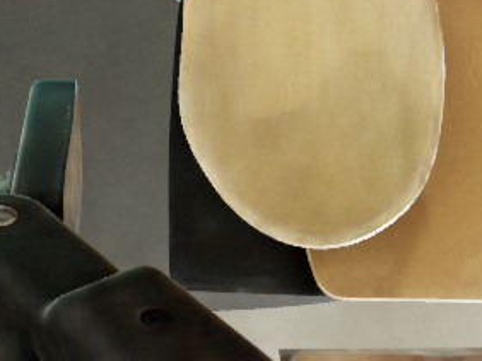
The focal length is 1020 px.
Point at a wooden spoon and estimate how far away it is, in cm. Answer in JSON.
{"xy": [346, 36], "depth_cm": 23.2}
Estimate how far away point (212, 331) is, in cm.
9.0
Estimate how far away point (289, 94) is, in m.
0.23
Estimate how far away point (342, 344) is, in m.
1.34
